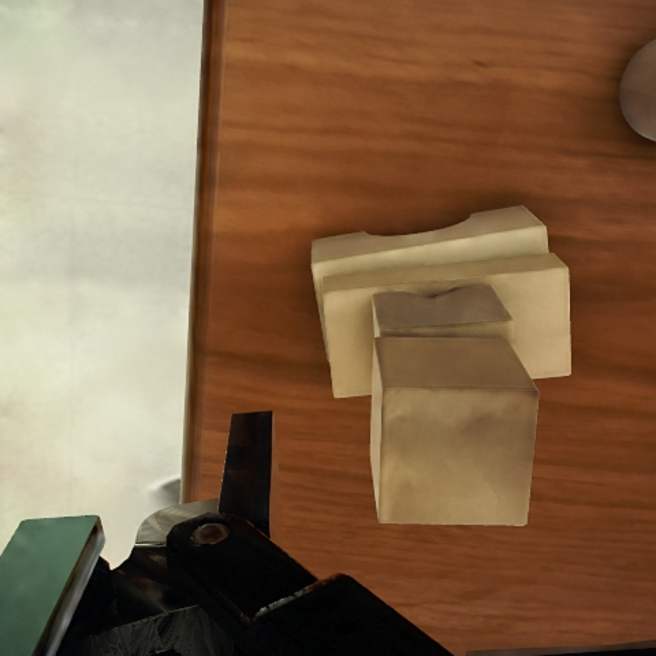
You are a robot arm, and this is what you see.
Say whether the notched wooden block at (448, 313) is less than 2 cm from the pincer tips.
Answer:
No.
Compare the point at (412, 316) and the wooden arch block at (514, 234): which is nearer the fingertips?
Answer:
Between the point at (412, 316) and the wooden arch block at (514, 234), the end effector is closest to the point at (412, 316).
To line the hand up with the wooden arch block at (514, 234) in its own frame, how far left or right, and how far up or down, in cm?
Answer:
Aligning the claw with the wooden arch block at (514, 234) in gripper coordinates takes 2.3 cm right and 1.8 cm up.
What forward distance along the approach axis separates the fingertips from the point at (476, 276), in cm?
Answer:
The point at (476, 276) lies ahead of the gripper tips, along the gripper axis, by 6.1 cm.
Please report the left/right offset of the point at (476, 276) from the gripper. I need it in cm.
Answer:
Compared with the fingertips, the point at (476, 276) sits off to the side by 1.1 cm right.
